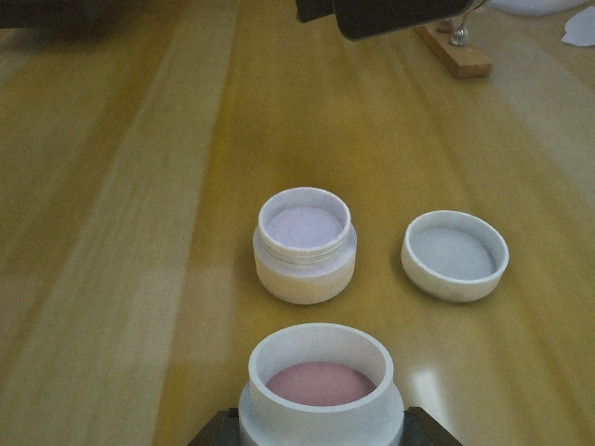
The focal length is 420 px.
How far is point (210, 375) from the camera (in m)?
0.12
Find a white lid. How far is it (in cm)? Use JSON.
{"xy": [442, 242], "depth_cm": 14.8}
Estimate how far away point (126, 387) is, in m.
0.12
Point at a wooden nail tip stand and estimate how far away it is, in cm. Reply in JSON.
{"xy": [448, 54], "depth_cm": 25.1}
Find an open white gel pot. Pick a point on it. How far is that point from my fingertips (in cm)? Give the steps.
Where the fingertips would meet: pixel (320, 433), depth ≈ 9.0 cm
Open white gel pot: pixel (289, 225), depth ≈ 13.8 cm
Ahead = object depth − fingertip depth = 13.8 − 9.0 = 4.8 cm
Right of the fingertips ≈ -0.8 cm
Down from the fingertips ≈ -4.5 cm
Straight-line distance = √(ahead² + right² + down²) = √(4.8² + (-0.8)² + (-4.5)²) = 6.6 cm
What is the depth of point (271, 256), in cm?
12.8
